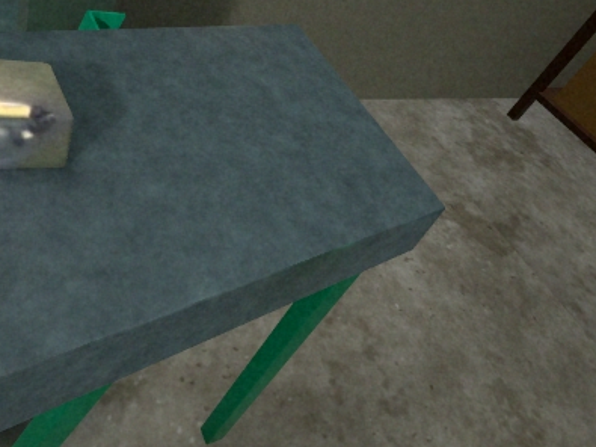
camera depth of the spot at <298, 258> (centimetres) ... 34.7
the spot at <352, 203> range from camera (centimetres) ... 40.6
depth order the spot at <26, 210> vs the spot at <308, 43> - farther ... spot at <308, 43>
